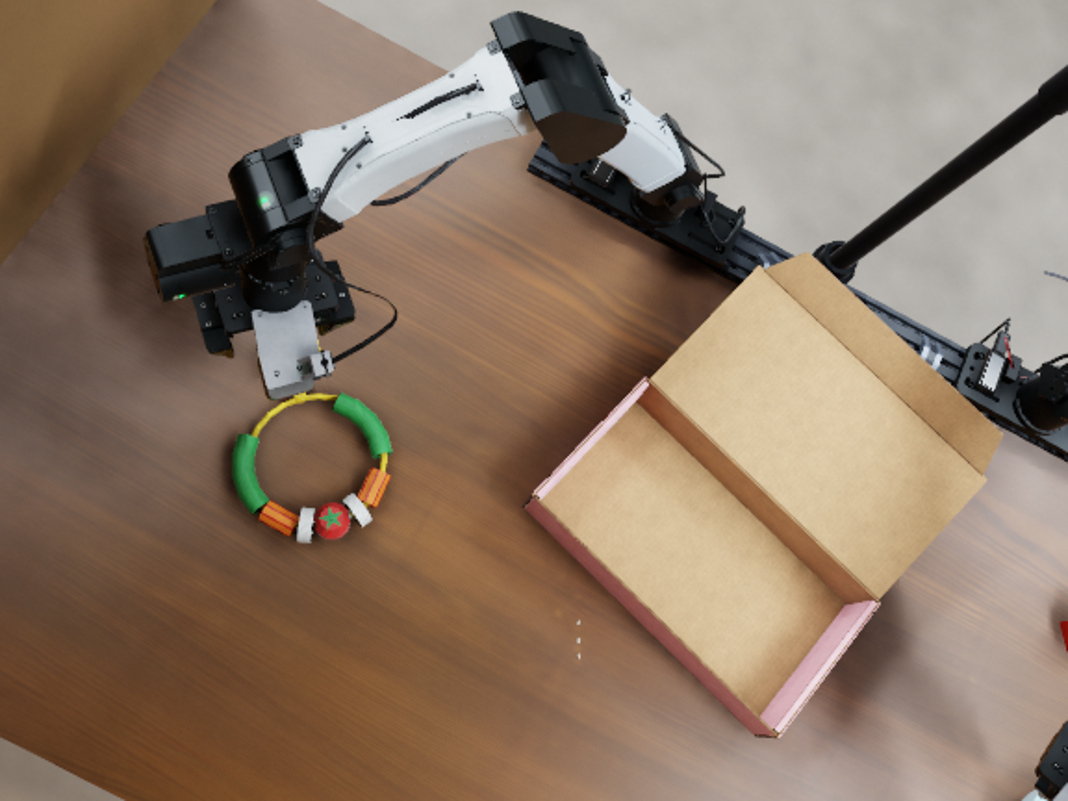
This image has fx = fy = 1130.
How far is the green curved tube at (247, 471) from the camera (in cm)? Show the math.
True span ≈ 7.9 cm
Edges: (241, 434), (254, 513)
Span in pixels = sqrt((254 - 241)^2 + (513 - 434)^2) = 80 px
Depth = focal length * true span / span in pixels = 1130 * 7.9 / 80 = 111.6 cm
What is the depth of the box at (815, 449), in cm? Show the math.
True span ≈ 38.7 cm
Edges: (644, 626), (913, 349)
Span in pixels = sqrt((913 - 644)^2 + (626 - 349)^2) = 386 px
Depth = focal length * true span / span in pixels = 1130 * 38.7 / 386 = 113.3 cm
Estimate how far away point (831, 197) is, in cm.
228.6
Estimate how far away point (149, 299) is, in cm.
115.2
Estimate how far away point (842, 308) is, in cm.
115.6
